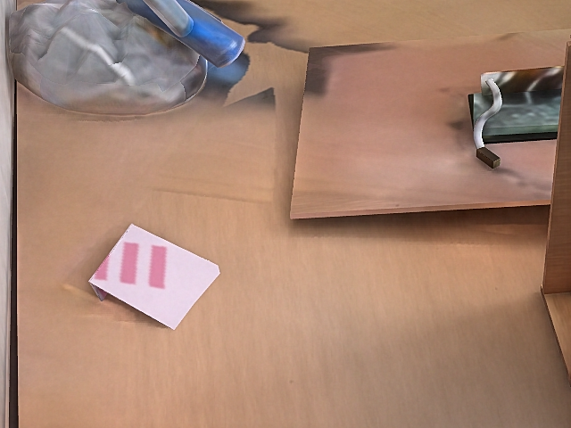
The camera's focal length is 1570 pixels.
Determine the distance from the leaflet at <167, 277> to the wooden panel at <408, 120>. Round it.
About 0.3 metres apart.

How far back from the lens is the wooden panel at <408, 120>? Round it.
The wooden panel at <408, 120> sits about 1.5 metres away.

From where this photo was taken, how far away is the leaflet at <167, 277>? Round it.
Roughly 1.4 metres from the viewpoint.

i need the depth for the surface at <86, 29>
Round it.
The depth is 1.6 metres.

